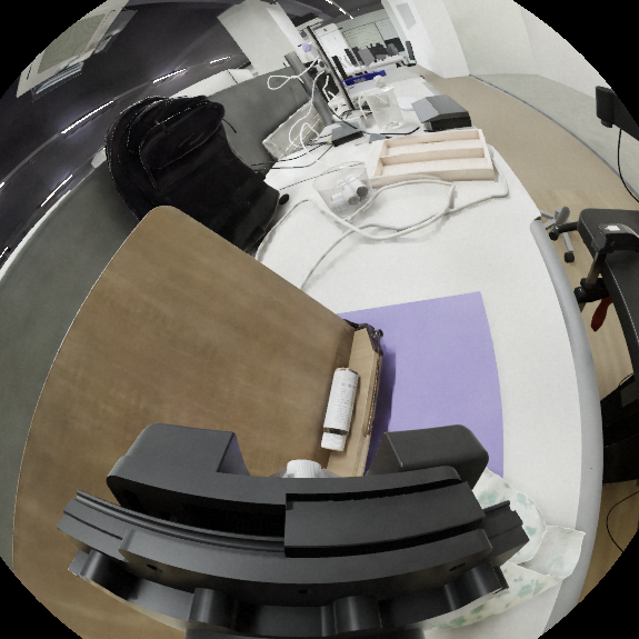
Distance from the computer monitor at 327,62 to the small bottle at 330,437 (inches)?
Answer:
40.9
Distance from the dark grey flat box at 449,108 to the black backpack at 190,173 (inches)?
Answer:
28.7
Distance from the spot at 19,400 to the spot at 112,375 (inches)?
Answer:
16.8
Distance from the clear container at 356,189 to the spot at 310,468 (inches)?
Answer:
17.6
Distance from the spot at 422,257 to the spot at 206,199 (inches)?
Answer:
17.5
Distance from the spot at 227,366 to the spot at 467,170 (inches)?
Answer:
19.9
